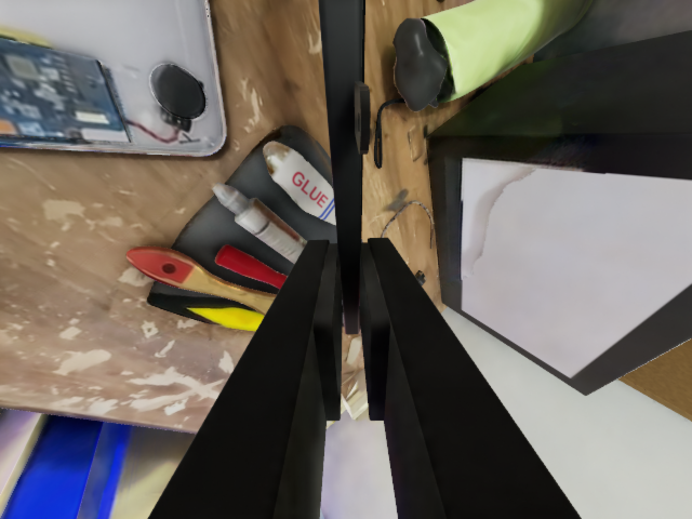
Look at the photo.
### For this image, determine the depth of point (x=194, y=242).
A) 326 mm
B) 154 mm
B

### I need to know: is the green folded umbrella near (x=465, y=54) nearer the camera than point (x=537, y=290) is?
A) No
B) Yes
B

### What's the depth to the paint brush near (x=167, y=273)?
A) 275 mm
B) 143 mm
B

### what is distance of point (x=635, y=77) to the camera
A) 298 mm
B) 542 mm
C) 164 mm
C

